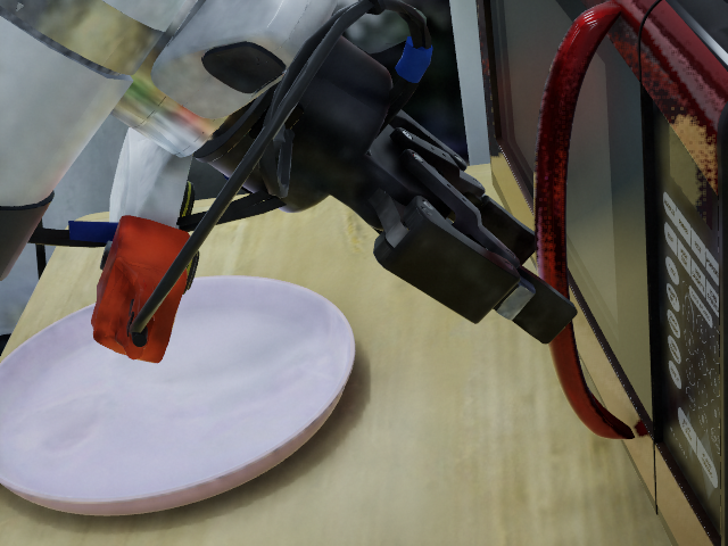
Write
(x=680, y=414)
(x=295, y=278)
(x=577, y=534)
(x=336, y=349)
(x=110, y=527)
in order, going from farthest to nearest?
(x=295, y=278), (x=336, y=349), (x=110, y=527), (x=577, y=534), (x=680, y=414)

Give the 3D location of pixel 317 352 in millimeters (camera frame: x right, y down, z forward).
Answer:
(-30, 51, 946)

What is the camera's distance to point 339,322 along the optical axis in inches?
36.98

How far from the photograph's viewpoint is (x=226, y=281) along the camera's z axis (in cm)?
101.4

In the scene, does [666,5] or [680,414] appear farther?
[680,414]

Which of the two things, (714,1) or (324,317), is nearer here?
(714,1)

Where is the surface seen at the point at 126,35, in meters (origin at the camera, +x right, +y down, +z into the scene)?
(-0.076, -0.076, 0.466)

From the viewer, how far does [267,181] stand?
1.648 ft

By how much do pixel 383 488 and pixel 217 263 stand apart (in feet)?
1.05

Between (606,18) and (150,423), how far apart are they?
0.43 metres

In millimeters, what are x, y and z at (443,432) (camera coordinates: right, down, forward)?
(46, 93, 852)

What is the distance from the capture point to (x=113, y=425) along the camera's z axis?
0.91 metres

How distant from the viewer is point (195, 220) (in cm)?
59.7

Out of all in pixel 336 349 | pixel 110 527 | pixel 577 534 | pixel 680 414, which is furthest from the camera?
pixel 336 349

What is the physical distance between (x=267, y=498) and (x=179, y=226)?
273mm

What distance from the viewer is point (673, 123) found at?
1.838 ft

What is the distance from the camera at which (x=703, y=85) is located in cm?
52.2

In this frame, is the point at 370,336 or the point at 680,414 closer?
the point at 680,414

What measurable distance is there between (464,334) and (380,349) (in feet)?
0.18

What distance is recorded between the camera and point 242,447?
2.846 ft

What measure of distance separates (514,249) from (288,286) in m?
0.32

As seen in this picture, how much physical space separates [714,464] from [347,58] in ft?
0.74

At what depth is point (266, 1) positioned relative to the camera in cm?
52.3
